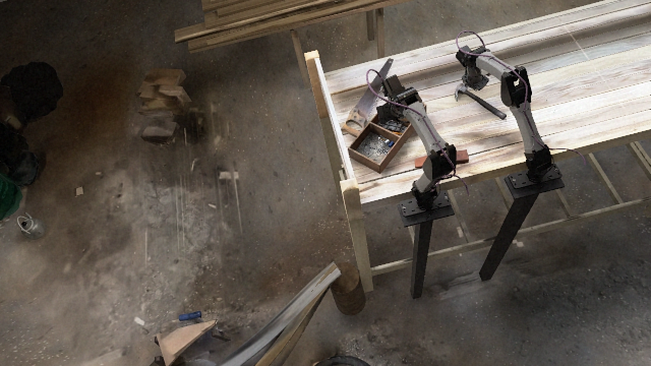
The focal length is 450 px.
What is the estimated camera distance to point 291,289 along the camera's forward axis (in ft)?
10.006

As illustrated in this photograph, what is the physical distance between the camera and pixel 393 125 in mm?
2074

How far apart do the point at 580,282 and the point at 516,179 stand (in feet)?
4.540

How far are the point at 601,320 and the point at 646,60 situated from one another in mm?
1497

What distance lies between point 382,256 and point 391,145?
1234 mm

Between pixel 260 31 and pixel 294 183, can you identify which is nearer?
pixel 260 31

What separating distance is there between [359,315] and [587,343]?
132.5 centimetres

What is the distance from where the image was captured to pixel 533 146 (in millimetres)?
1727

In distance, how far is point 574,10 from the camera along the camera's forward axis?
7.557ft

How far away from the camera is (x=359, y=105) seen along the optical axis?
2173 mm

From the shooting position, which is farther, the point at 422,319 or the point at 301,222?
the point at 301,222

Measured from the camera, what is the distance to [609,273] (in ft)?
9.157

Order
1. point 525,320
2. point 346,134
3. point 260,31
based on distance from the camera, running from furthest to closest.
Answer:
point 260,31, point 525,320, point 346,134

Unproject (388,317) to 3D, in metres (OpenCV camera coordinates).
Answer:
(0.394, 0.849, 2.864)

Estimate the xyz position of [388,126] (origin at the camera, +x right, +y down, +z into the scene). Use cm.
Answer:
(28.7, -25.9, 208.3)

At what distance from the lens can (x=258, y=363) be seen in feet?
8.041

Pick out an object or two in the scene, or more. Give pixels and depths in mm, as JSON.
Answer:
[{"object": "brown wooden compartmented box", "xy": [368, 132], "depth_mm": 2079}, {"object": "long curved strip", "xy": [284, 328], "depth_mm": 2466}, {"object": "hand saw", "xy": [358, 113], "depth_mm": 2149}]

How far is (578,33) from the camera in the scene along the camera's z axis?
7.306ft
